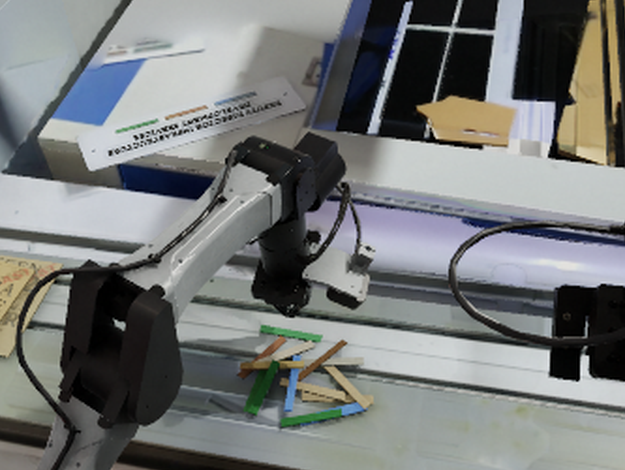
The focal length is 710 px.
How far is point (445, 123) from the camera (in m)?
1.711
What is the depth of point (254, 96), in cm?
139.7
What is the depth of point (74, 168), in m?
1.415
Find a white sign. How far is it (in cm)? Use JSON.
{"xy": [237, 111], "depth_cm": 136.9}
